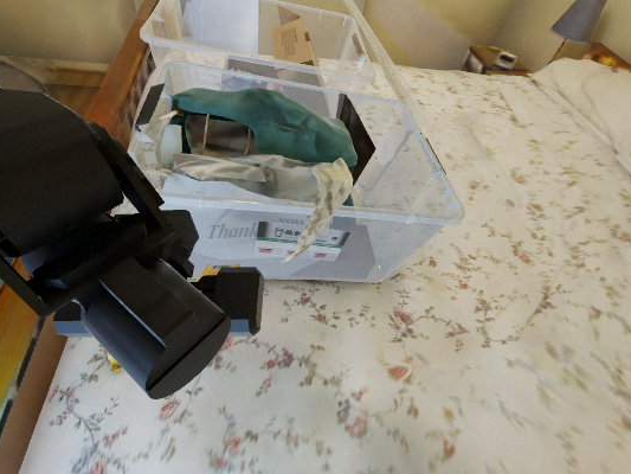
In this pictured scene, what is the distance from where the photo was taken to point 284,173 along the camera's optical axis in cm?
51.0

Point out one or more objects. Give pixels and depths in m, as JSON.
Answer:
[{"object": "crumpled plastic bag", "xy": [282, 173], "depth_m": 0.509}, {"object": "pillow", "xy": [567, 96], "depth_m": 1.395}]

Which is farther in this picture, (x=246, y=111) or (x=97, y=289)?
(x=246, y=111)

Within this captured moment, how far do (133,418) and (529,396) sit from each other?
68.7 cm

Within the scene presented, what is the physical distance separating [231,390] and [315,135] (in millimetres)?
440

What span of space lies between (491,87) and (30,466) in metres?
1.838

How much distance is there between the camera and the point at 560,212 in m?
0.958

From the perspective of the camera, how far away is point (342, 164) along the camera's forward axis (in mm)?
497

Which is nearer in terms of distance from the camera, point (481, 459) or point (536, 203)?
point (481, 459)

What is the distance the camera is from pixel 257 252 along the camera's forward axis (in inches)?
22.86

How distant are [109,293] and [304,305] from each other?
0.503 m

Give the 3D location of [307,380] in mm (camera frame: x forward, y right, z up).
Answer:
(556, -15, -249)

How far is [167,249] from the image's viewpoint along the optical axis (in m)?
0.268

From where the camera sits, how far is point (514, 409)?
58.2cm

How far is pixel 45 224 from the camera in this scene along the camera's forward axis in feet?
0.494

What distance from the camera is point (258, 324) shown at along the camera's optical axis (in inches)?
11.52

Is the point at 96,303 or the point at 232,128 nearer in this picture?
the point at 96,303

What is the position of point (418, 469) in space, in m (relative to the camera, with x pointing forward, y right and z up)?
(0.494, 0.159, -0.359)
